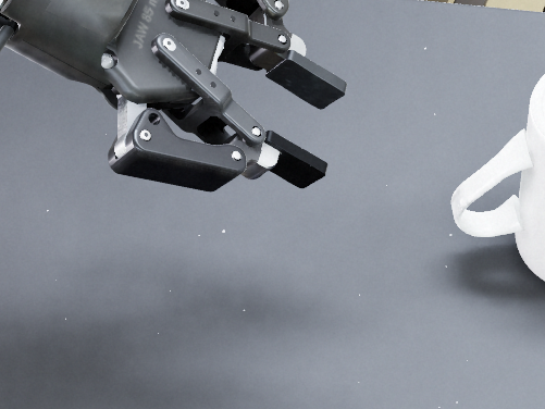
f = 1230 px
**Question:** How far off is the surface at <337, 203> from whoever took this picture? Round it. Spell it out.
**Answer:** Seventy-eight centimetres

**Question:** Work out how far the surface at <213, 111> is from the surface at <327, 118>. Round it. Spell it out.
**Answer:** Twenty-five centimetres

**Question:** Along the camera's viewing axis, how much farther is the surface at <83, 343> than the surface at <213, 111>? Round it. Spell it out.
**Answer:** Eighteen centimetres

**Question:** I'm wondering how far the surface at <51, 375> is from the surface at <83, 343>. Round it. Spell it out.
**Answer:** Three centimetres

